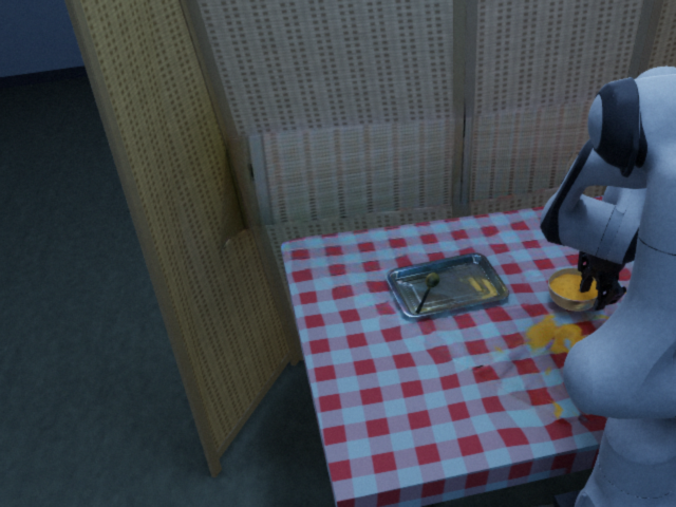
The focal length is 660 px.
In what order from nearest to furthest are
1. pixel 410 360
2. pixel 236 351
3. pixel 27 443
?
pixel 410 360, pixel 236 351, pixel 27 443

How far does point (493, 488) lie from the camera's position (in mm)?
1216

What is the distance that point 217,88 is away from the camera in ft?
5.868

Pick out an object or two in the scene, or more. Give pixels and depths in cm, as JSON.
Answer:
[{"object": "silver metal tray", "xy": [458, 278], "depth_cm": 160.6}, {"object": "beige bowl", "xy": [564, 301], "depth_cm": 144.5}]

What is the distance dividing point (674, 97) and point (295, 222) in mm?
1403

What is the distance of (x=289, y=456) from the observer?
2.094 meters

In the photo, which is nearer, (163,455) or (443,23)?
(443,23)

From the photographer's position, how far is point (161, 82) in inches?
63.33

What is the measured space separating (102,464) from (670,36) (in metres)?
2.138

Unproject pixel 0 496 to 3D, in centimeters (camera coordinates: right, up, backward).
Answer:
(-104.3, -75.2, -205.5)

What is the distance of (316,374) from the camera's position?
1.389 meters

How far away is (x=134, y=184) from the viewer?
146.3cm

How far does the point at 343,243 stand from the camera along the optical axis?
1.762 meters

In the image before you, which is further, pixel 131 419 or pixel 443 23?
pixel 131 419

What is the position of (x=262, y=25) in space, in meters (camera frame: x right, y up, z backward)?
(-0.193, 0.581, -1.698)

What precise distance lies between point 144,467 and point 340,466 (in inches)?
44.51

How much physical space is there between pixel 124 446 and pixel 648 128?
192.4cm

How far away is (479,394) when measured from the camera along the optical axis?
4.309ft
